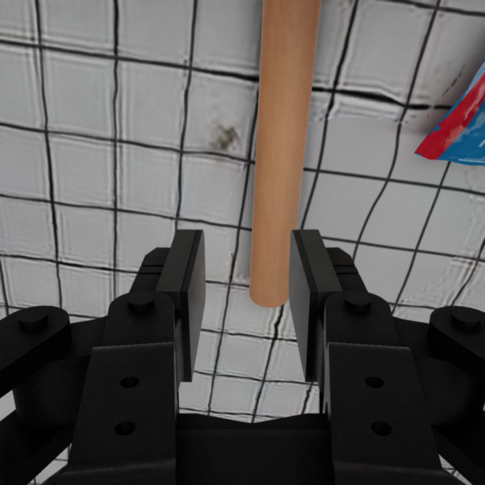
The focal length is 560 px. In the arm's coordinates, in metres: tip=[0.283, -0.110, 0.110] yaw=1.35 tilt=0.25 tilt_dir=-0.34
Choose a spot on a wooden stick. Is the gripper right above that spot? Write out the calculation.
Wooden stick: pixel (281, 21)
Spot straight below the gripper: (255, 50)
Error right in the picture ≈ 0.011 m
Error up in the picture ≈ 0.022 m
Picture right, in the arm's axes = (cos(yaw), sin(yaw)) = (cos(1.35), sin(1.35)) = (0.219, 0.976)
Picture up, in the arm's axes = (-sin(yaw), cos(yaw)) = (-0.976, 0.219)
Move = error right × picture right + error up × picture up = 0.011 × (0.219, 0.976) + 0.022 × (-0.976, 0.219) = (-0.019, 0.016) m
New position = tip + move = (0.283, -0.110) + (-0.019, 0.016) = (0.264, -0.094) m
Length of the move = √((-0.019)² + 0.016²) = 0.025 m
Lined up (within 0.02 m)? 0.025 ≥ 0.02, so no
